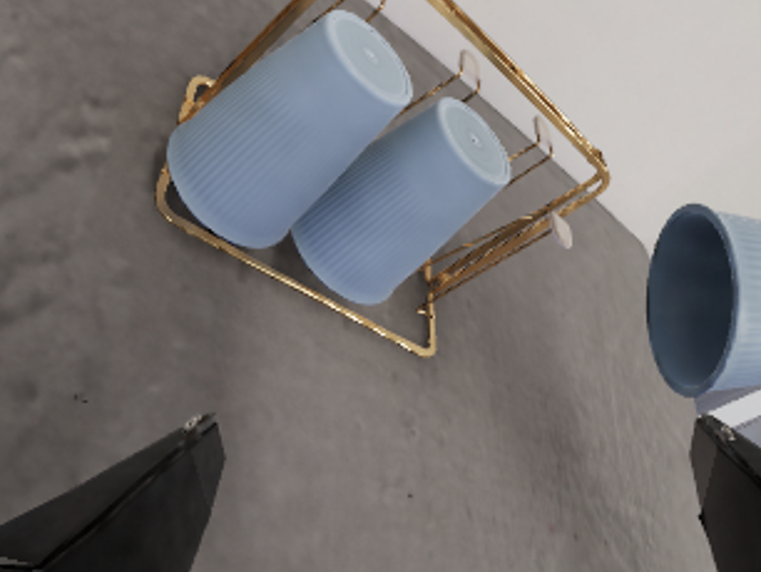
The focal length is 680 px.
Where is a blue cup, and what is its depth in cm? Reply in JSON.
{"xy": [458, 162], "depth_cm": 32.9}
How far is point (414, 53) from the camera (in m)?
0.704
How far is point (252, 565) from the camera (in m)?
0.303
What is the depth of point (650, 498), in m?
0.705
